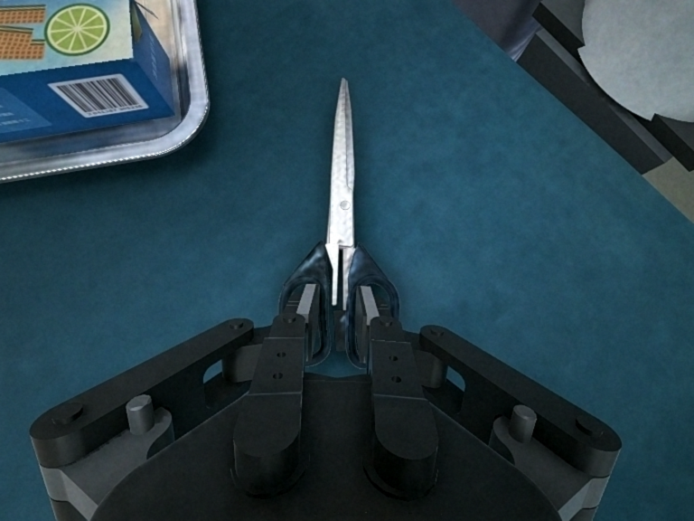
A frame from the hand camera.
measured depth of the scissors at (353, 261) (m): 0.165
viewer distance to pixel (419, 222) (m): 0.196
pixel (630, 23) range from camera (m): 0.200
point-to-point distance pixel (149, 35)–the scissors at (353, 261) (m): 0.190
